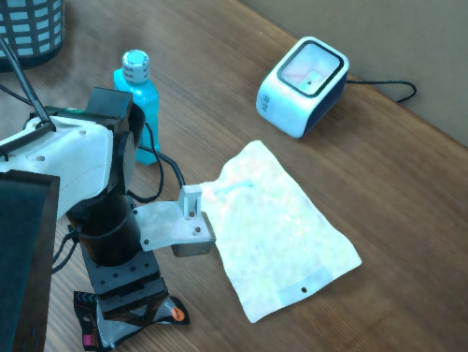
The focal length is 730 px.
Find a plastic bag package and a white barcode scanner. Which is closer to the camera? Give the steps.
Plastic bag package: pixel (265, 236), depth ≈ 91.5 cm
White barcode scanner: pixel (317, 89), depth ≈ 104.9 cm
Comparison: 91.5 < 104.9
Answer: plastic bag package
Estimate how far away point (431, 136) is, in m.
1.080
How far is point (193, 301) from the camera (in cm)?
87.4
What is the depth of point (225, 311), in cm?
86.9
